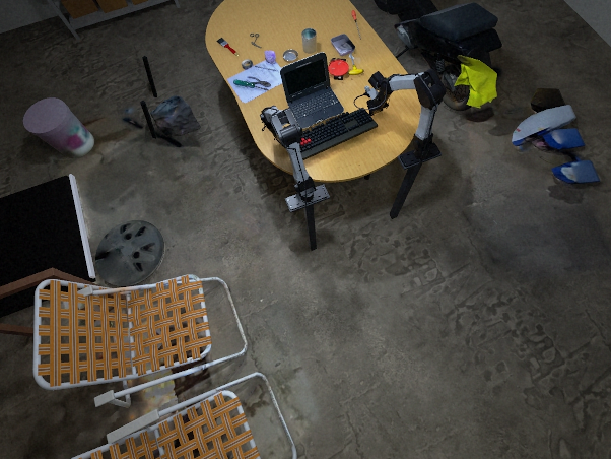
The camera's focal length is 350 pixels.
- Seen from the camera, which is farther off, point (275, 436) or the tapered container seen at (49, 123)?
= tapered container seen at (49, 123)
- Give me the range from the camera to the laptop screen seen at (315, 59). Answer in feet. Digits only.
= 6
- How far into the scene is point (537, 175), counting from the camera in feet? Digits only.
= 8
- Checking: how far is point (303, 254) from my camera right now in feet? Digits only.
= 8
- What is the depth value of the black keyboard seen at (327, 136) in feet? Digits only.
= 6
